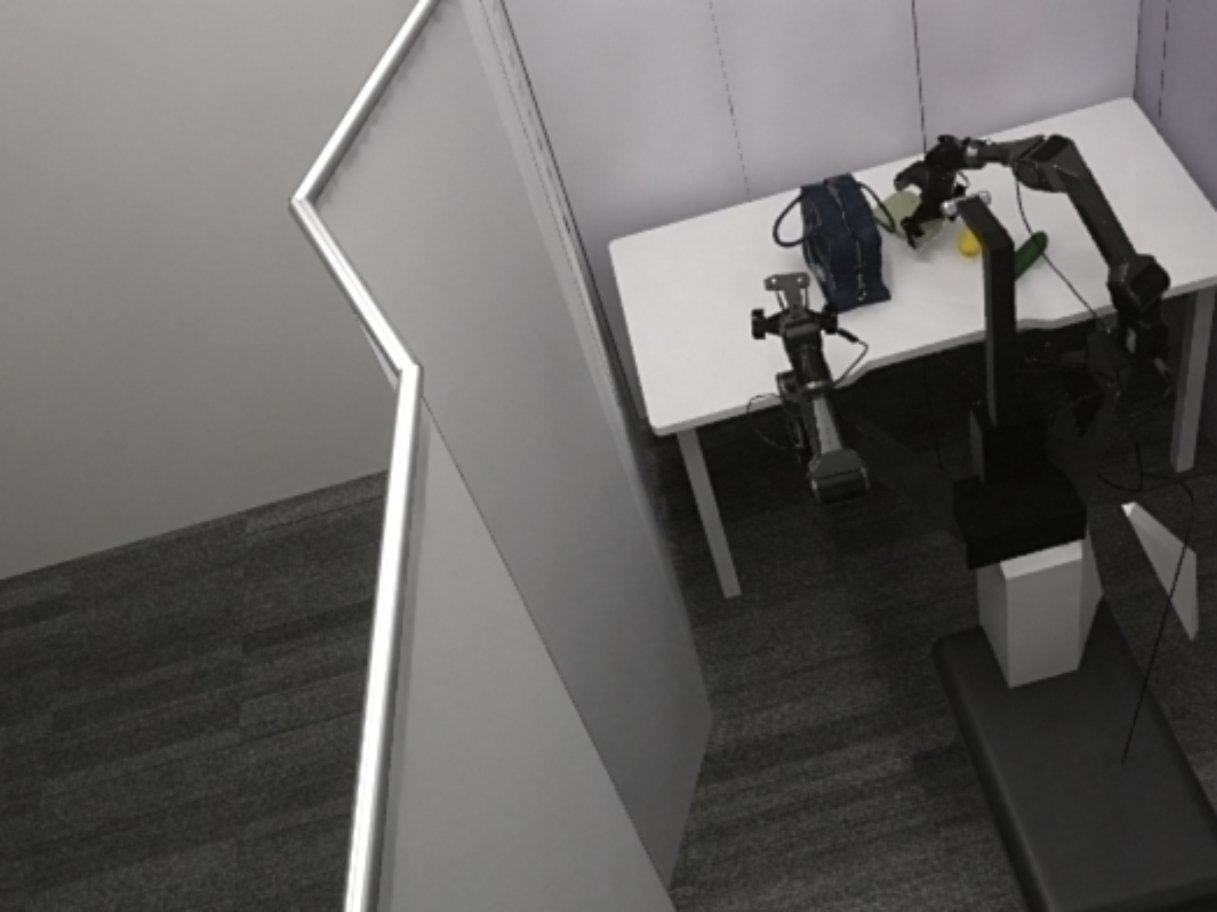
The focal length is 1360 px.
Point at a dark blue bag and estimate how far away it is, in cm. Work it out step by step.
Location: (831, 212)
Endpoints: (800, 189), (888, 290)
Span in pixels = sqrt((888 - 800)**2 + (290 - 189)**2) = 134 px
Real span ~ 27.0 cm
Distance = focal length * real span / span in pixels = 1360 * 27.0 / 134 = 274.0 cm
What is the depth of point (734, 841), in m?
2.837
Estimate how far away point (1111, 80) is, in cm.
299.4
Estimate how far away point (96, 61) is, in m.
2.756
